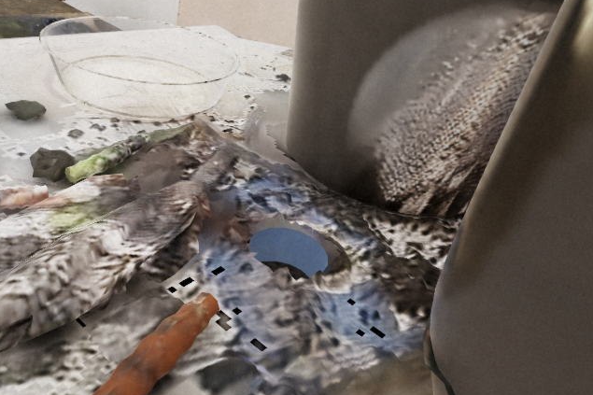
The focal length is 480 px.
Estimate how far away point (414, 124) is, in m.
0.251
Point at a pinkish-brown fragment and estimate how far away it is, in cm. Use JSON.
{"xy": [15, 195], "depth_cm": 22.5}
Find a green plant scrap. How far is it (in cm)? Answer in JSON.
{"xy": [120, 150], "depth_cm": 27.5}
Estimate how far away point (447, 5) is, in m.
0.212
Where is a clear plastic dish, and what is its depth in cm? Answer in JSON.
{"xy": [124, 67], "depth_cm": 39.9}
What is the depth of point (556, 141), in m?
0.081
